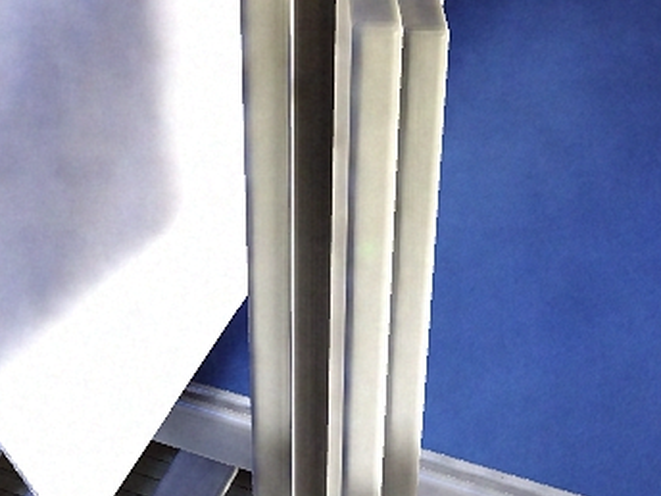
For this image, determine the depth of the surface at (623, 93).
58.7 cm
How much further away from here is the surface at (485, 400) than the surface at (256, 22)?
36.8 cm
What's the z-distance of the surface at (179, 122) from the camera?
44.2 cm
